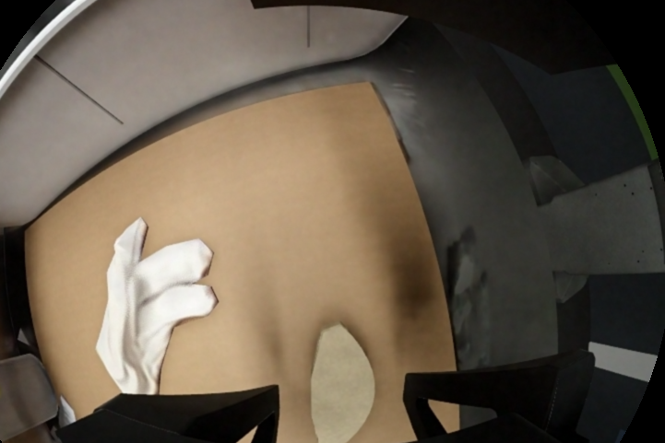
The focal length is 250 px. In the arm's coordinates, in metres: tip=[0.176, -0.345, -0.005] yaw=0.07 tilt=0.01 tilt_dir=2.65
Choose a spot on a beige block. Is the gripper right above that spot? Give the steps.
Beige block: pixel (344, 378)
Where the gripper would land: (341, 385)
Gap right in the image ≈ 0.002 m
Gap up in the image ≈ 0.004 m
Image right, in the arm's axes = (cos(yaw), sin(yaw)) = (cos(0.07), sin(0.07)) = (0.998, 0.070)
Image up, in the arm's axes = (-sin(yaw), cos(yaw)) = (-0.070, 0.998)
Move = gap right × image right + gap up × image up = 0.002 × (0.998, 0.070) + 0.004 × (-0.070, 0.998) = (0.002, 0.004) m
Target = tip + move = (0.176, -0.345) + (0.002, 0.004) = (0.178, -0.341) m
Distance to move = √(0.002² + 0.004²) = 0.004 m
Lined up (within 0.02 m)? 0.004 < 0.02, so yes
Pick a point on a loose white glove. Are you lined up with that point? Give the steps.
Loose white glove: pixel (148, 288)
Where the gripper would land: (341, 385)
Gap right in the image ≈ -0.102 m
Gap up in the image ≈ 0.044 m
Image right, in the arm's axes = (cos(yaw), sin(yaw)) = (cos(0.07), sin(0.07)) = (0.998, 0.070)
Image up, in the arm's axes = (-sin(yaw), cos(yaw)) = (-0.070, 0.998)
Move = gap right × image right + gap up × image up = -0.102 × (0.998, 0.070) + 0.044 × (-0.070, 0.998) = (-0.105, 0.037) m
Target = tip + move = (0.176, -0.345) + (-0.105, 0.037) = (0.071, -0.308) m
Distance to move = √((-0.105)² + 0.037²) = 0.111 m
Lined up (within 0.02 m)? 0.111 ≥ 0.02, so no
